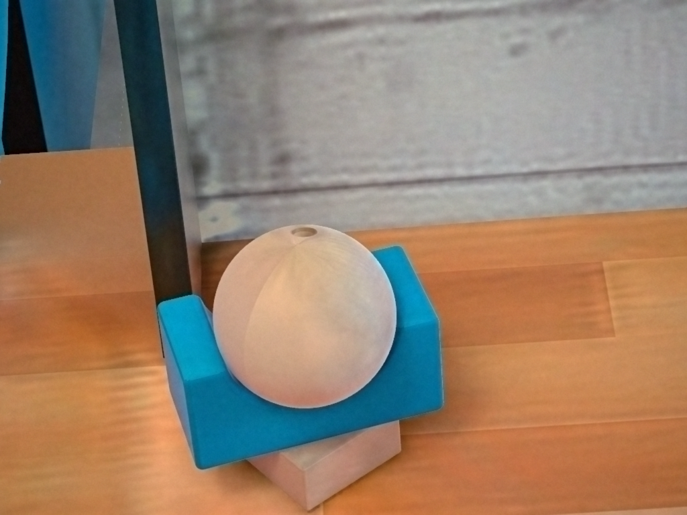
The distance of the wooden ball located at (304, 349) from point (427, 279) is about 11 centimetres.
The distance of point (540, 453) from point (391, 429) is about 4 centimetres.
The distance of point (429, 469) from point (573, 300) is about 7 centimetres.
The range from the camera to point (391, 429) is 53 centimetres.
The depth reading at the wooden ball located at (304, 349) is 48 centimetres.
